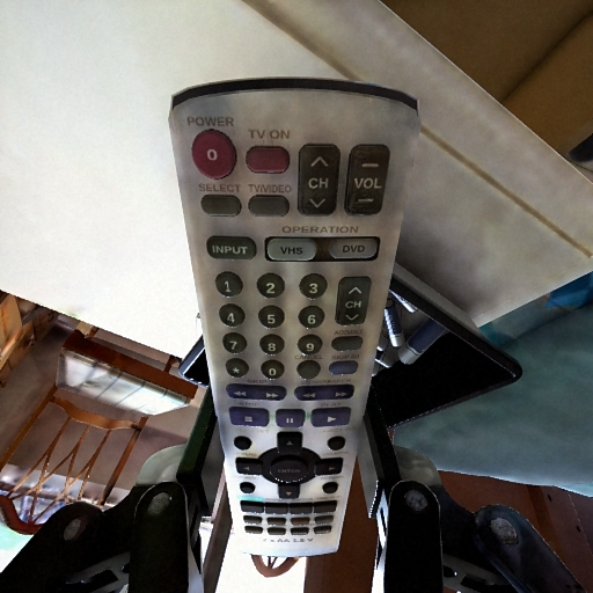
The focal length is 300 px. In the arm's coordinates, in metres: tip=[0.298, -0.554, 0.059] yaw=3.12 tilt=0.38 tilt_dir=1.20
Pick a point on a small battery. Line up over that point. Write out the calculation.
Small battery: at (396, 331)
Going straight down, the gripper lands at: (314, 241)
Offset right in the picture ≈ 0.063 m
Offset up in the picture ≈ -0.062 m
Picture right, in the arm's axes = (cos(yaw), sin(yaw)) = (cos(3.12), sin(3.12)) = (-1.000, 0.022)
Picture up, in the arm's axes = (-sin(yaw), cos(yaw)) = (-0.022, -1.000)
Move = offset right * picture right + offset up * picture up = 0.063 * (-1.000, 0.022) + (-0.062) * (-0.022, -1.000) = (-0.062, 0.063) m
Target = tip + move = (0.298, -0.554) + (-0.062, 0.063) = (0.236, -0.491) m
Length of the move = sqrt((-0.062)^2 + 0.063^2) = 0.088 m
Lined up already (within 0.02 m)? 0.088 >= 0.02, so no
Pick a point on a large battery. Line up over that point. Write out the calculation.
Large battery: at (427, 335)
Going straight down, the gripper lands at: (314, 241)
Offset right in the picture ≈ 0.084 m
Offset up in the picture ≈ -0.058 m
Picture right, in the arm's axes = (cos(yaw), sin(yaw)) = (cos(3.12), sin(3.12)) = (-1.000, 0.022)
Picture up, in the arm's axes = (-sin(yaw), cos(yaw)) = (-0.022, -1.000)
Move = offset right * picture right + offset up * picture up = 0.084 * (-1.000, 0.022) + (-0.058) * (-0.022, -1.000) = (-0.083, 0.060) m
Target = tip + move = (0.298, -0.554) + (-0.083, 0.060) = (0.215, -0.494) m
Length of the move = sqrt((-0.083)^2 + 0.060^2) = 0.102 m
Lined up already (within 0.02 m)? 0.102 >= 0.02, so no
